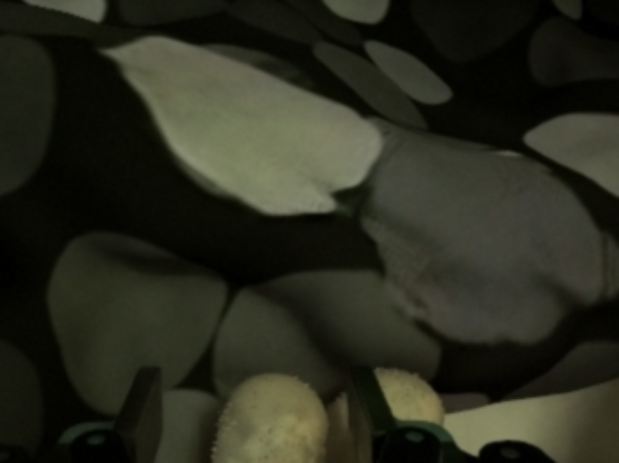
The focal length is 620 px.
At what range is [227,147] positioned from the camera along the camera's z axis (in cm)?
22.8

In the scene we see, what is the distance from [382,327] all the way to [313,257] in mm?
36

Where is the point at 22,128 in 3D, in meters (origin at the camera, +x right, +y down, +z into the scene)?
(-0.108, -0.039, 0.223)

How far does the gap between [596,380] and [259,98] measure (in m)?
0.21

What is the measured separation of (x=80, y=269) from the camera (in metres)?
0.25

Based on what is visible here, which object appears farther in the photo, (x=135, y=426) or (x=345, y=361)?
(x=345, y=361)

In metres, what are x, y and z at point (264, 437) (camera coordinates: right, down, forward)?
(-0.012, 0.055, 0.164)

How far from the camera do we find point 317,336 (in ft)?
0.81

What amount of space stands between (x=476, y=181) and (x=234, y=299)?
114 millimetres

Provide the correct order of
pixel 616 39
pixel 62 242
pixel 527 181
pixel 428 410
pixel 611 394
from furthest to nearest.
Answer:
pixel 616 39 > pixel 611 394 > pixel 527 181 > pixel 62 242 > pixel 428 410

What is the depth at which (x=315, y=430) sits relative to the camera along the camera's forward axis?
0.17m

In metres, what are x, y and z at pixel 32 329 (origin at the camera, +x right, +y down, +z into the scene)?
(-0.106, 0.038, 0.227)

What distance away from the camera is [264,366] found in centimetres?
26.1

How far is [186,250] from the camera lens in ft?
0.75

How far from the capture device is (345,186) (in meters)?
0.25

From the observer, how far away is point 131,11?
1.054 ft

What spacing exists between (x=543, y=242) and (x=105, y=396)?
201mm

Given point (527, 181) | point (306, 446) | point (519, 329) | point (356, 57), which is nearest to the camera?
point (306, 446)

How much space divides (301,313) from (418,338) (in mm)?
48

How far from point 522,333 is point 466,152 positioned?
8.5 cm

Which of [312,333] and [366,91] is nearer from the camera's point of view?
[312,333]

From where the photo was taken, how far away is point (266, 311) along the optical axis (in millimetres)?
260
